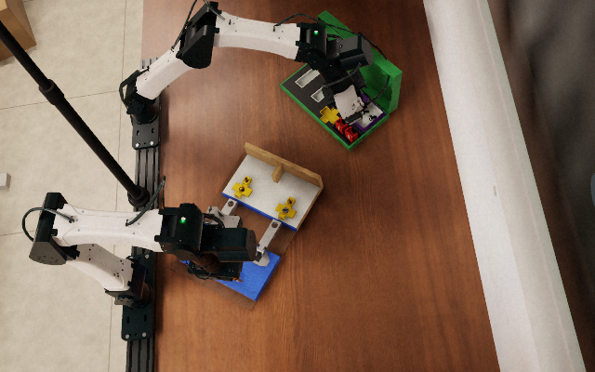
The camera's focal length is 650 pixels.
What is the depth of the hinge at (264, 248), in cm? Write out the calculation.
Real size ≈ 11.4 cm
Edge pixels: (258, 265), (276, 220)
Size in the image = √((276 − 258)² + (265 − 220)²) = 48 px
Distance = focal length × real size / size in the image = 650 × 11.4 / 48 = 154.4 cm
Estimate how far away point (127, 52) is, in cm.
283.3
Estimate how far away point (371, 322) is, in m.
1.412
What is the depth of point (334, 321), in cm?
142.4
